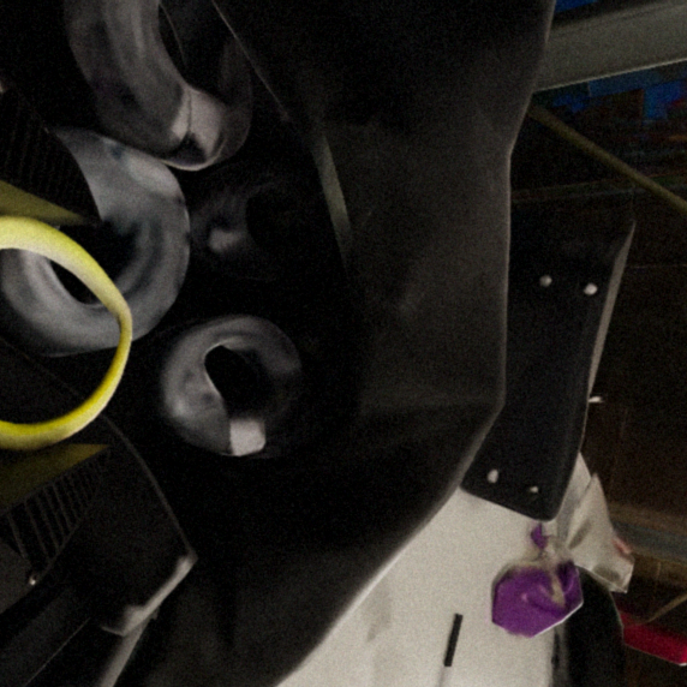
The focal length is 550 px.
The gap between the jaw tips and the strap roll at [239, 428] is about 6.2 inches.
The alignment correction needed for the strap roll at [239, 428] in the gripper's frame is 0.4 inches to the right and 2.3 inches down.
